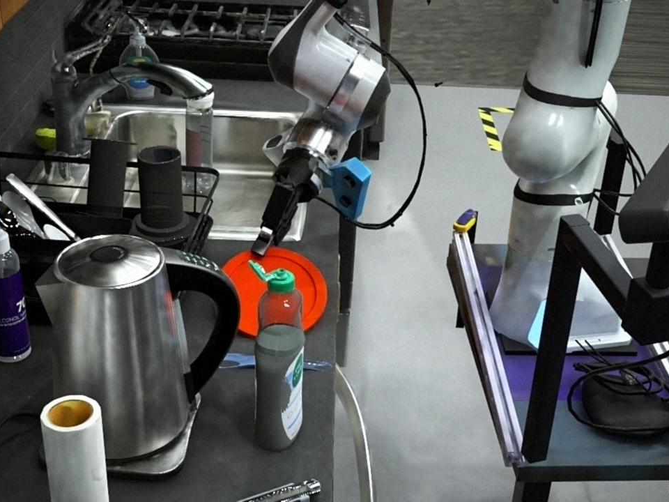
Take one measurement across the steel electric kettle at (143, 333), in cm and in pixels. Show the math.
Real size: about 24.9 cm
Opposite edges: (128, 235), (163, 451)
Size in the image = sqrt((163 - 128)^2 + (451 - 235)^2) = 219 px
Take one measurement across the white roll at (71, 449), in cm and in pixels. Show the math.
Real size: about 5.2 cm
Opposite edges: (44, 452), (103, 447)
Size in the image = sqrt((103 - 44)^2 + (452 - 447)^2) = 59 px
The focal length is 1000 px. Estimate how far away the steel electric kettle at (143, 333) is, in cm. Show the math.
Distance from the camera = focal length * real size / size in the image = 1000 * 24.9 / 219 = 113.7 cm
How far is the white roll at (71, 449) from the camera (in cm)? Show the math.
Distance from the camera = focal length * real size / size in the image = 1000 * 5.2 / 59 = 88.1 cm
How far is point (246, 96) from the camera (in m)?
2.171
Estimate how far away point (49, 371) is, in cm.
128.8
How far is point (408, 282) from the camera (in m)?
3.200
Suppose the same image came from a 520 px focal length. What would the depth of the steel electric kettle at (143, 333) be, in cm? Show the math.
Distance from the camera = focal length * real size / size in the image = 520 * 24.9 / 219 = 59.1 cm
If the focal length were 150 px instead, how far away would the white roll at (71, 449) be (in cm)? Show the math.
Distance from the camera = focal length * real size / size in the image = 150 * 5.2 / 59 = 13.2 cm
